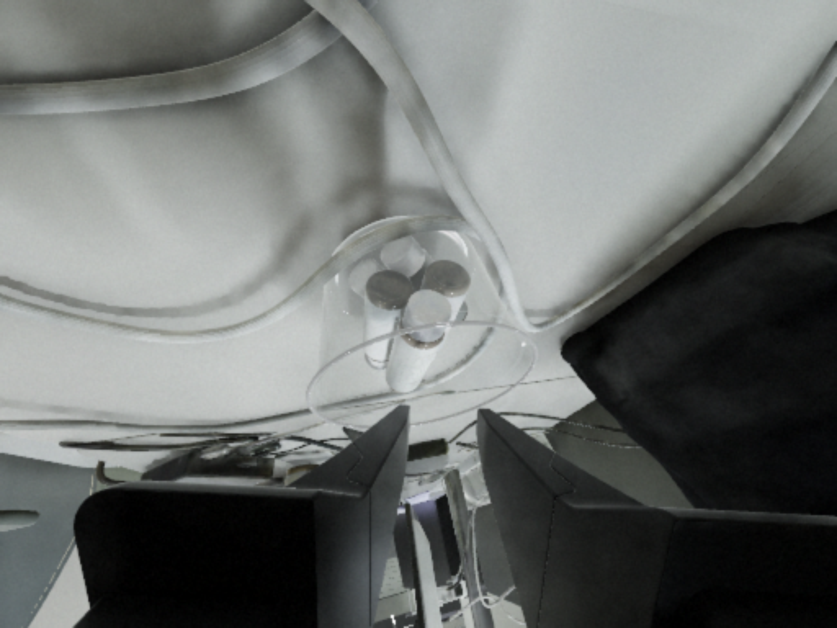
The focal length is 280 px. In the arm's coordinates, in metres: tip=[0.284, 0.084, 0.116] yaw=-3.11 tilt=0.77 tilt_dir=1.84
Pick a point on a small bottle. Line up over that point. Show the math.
Small bottle: pixel (409, 373)
Spot straight below the gripper: (423, 336)
Error right in the picture ≈ -0.007 m
Error up in the picture ≈ -0.037 m
Picture right, in the arm's axes = (cos(yaw), sin(yaw)) = (cos(-3.11), sin(-3.11)) = (-1.000, -0.032)
Picture up, in the arm's axes = (-sin(yaw), cos(yaw)) = (0.032, -1.000)
Move = error right · picture right + error up · picture up = -0.007 · (-1.000, -0.032) + (-0.037) · (0.032, -1.000) = (0.006, 0.037) m
Target = tip + move = (0.284, 0.084) + (0.006, 0.037) = (0.290, 0.121) m
Distance to move = √(0.006² + 0.037²) = 0.037 m
Lined up already (within 0.02 m)? 0.037 ≥ 0.02, so no
